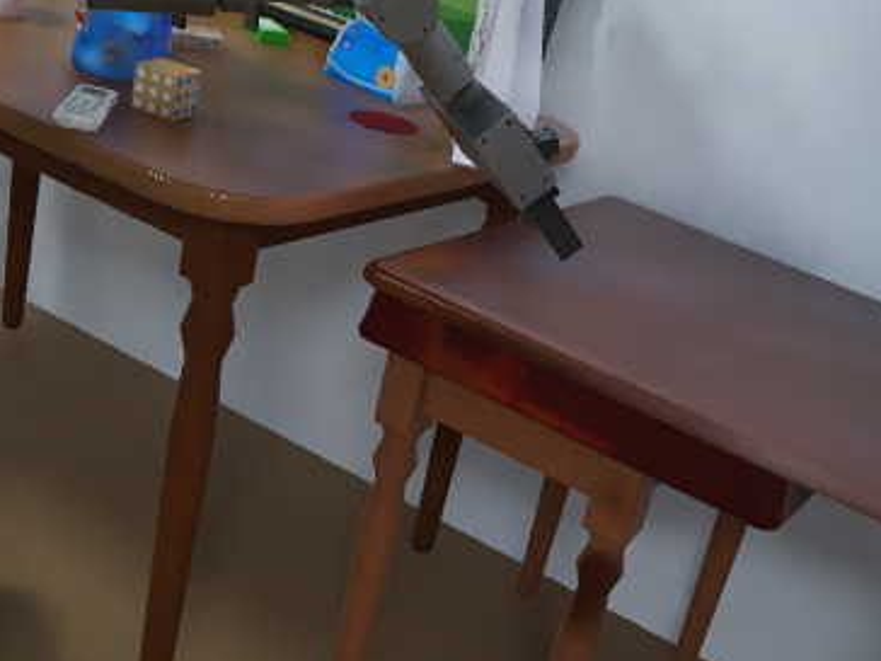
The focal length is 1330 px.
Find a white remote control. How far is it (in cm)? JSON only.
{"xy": [95, 107], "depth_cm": 146.5}
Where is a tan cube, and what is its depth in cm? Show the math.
Position in the image: (158, 95)
Endpoints: (133, 83), (197, 94)
Size in the image = √((197 − 133)² + (94 − 83)²) = 65 px
Real size ≈ 7.3 cm
Depth = focal length × real size ÷ size in the image = 1330 × 7.3 ÷ 65 = 149.4 cm
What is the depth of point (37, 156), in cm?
157.0
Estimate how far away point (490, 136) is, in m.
1.13
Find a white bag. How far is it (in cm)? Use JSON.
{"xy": [514, 56], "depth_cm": 164.8}
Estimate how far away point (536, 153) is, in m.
1.16
